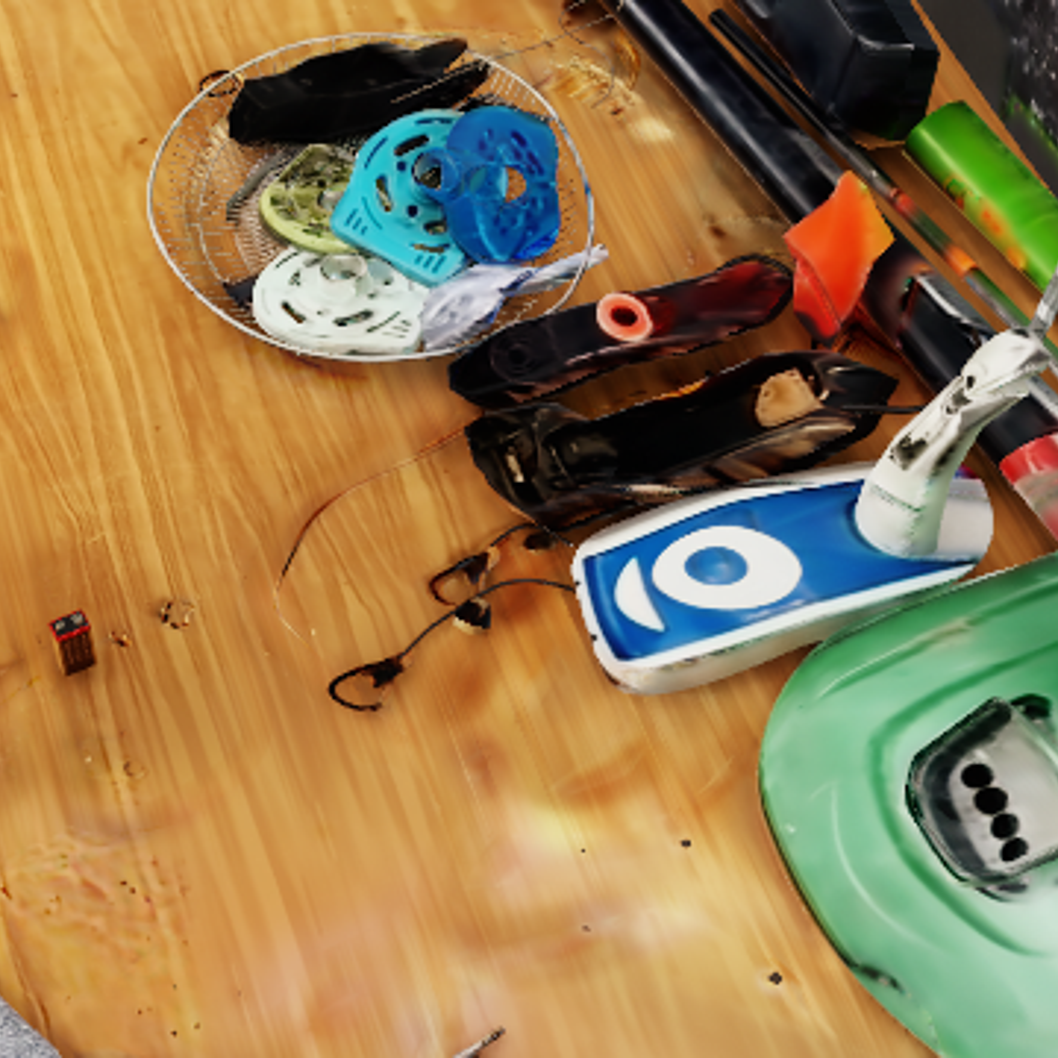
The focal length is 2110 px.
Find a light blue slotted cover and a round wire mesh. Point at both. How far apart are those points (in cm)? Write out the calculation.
Light blue slotted cover: at (415, 201), depth ≈ 154.7 cm
Round wire mesh: at (448, 310), depth ≈ 151.5 cm
Difference in the image plane ≈ 8.6 cm
Depth difference = 154.7 - 151.5 = 3.2 cm
Total distance = √(difference in the image plane² + depth difference²) = √(8.6² + 3.2²) = 9.2 cm
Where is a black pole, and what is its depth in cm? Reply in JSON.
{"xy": [677, 45], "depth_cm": 167.2}
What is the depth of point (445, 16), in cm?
178.1
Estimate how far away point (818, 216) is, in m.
1.542
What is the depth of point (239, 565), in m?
1.438
